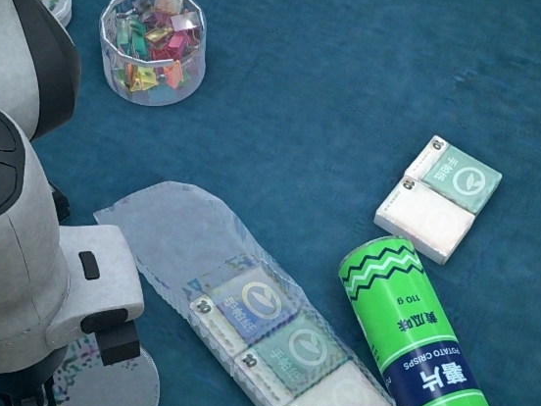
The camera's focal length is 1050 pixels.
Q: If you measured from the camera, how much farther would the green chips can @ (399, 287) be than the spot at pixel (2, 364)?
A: 180 mm.
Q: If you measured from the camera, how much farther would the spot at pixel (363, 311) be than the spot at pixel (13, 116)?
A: 209 mm.
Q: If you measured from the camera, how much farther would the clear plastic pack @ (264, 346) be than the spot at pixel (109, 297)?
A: 158 mm.
